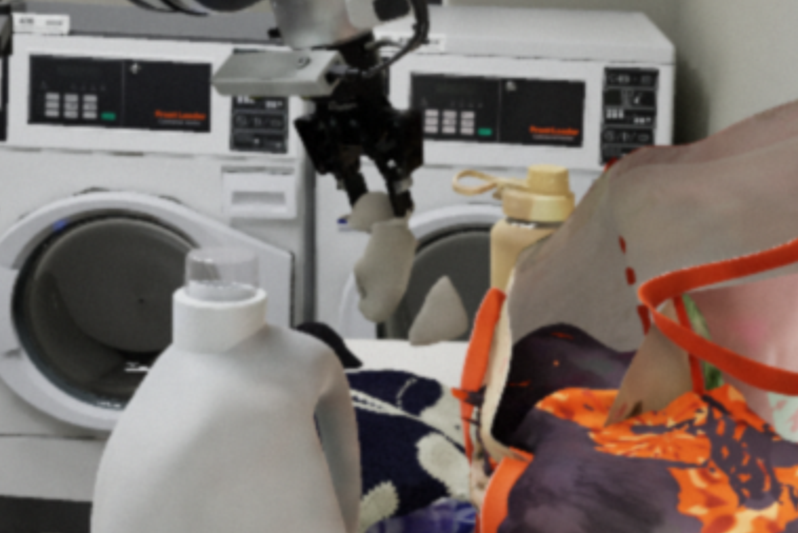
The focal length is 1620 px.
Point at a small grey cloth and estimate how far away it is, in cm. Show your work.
Position in the image: (380, 279)
Edges: (356, 261), (414, 249)
Apparent span = sqrt((414 - 356)^2 + (261 - 249)^2) = 59 px
True span ≈ 5.6 cm
Distance = focal length * true span / apparent span = 1620 * 5.6 / 59 = 153.8 cm
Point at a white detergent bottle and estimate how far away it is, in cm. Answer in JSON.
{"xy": [226, 449], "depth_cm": 100.5}
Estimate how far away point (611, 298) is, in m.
1.30
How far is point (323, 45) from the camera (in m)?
1.44
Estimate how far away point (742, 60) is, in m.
2.90
